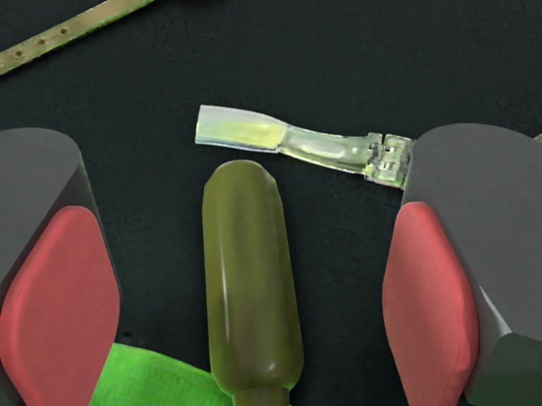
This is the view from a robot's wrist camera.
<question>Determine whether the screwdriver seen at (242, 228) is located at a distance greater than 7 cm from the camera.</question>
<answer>Yes.</answer>
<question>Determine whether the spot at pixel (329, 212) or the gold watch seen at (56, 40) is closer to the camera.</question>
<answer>spot at pixel (329, 212)</answer>
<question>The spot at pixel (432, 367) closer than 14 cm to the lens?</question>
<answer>Yes.</answer>
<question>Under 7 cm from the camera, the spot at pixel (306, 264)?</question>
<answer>No.</answer>
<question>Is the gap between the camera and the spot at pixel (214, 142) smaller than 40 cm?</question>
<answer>Yes.</answer>
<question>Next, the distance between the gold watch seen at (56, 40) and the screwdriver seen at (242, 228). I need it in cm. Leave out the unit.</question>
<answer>11</answer>
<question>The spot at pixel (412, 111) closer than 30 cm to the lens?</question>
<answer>Yes.</answer>
